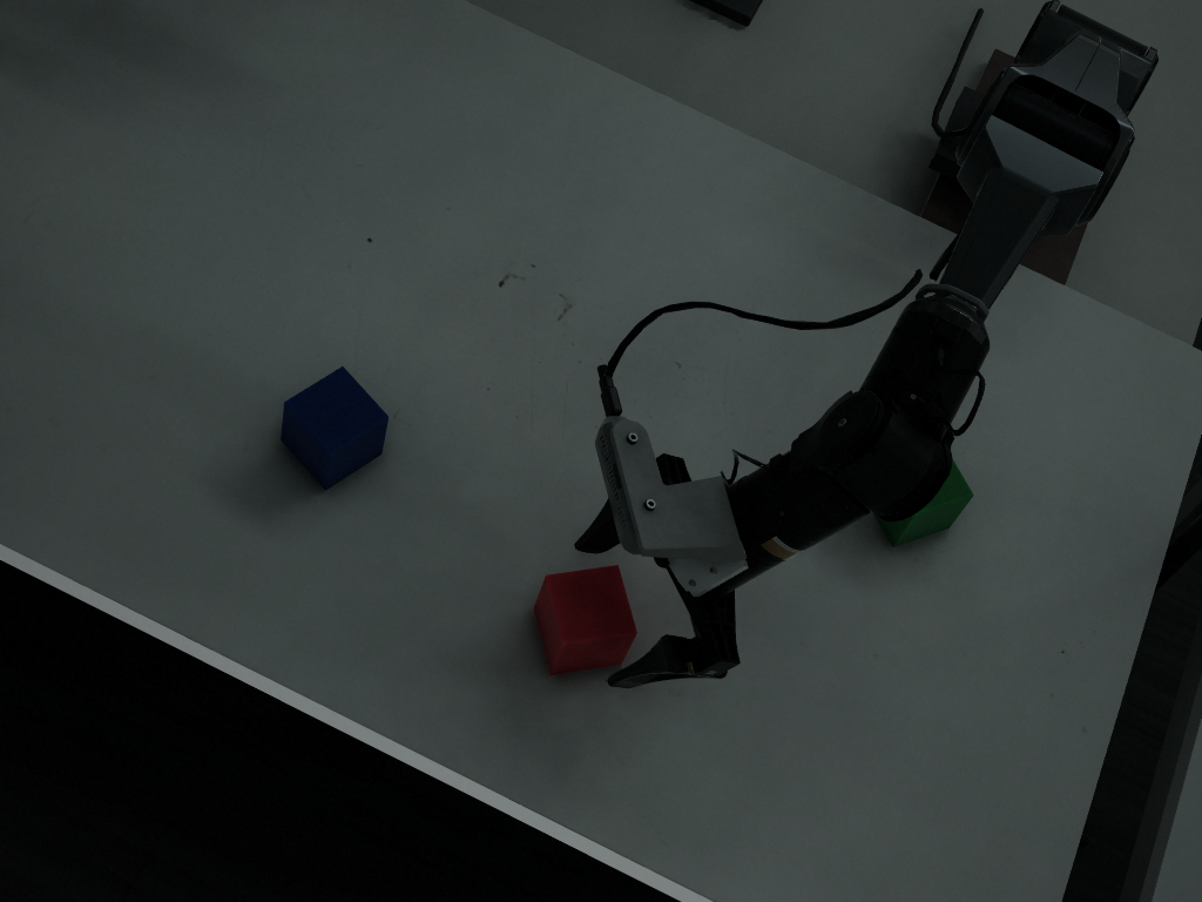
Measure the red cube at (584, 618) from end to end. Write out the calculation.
True size ≈ 7.0 cm
Edge pixels: (577, 570), (592, 669)
Size in the image = √((592 - 577)² + (669 - 570)²) = 100 px
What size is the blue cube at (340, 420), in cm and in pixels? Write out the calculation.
True size ≈ 6.9 cm
Edge pixels: (297, 459), (369, 395)
Size in the image = √((369 - 297)² + (459 - 395)²) = 96 px
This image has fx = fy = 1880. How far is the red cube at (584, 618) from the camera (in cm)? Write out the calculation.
Distance = focal length · true size / size in the image = 1880 · 7.0 / 100 = 131.6 cm
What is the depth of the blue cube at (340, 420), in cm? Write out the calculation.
Distance = focal length · true size / size in the image = 1880 · 6.9 / 96 = 135.1 cm
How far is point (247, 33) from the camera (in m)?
1.474
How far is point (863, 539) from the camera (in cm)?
134.6
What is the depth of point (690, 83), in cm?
159.3
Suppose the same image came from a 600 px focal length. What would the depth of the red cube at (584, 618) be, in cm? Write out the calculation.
Distance = focal length · true size / size in the image = 600 · 7.0 / 100 = 42.0 cm
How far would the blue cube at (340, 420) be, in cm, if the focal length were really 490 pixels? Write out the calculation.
Distance = focal length · true size / size in the image = 490 · 6.9 / 96 = 35.2 cm
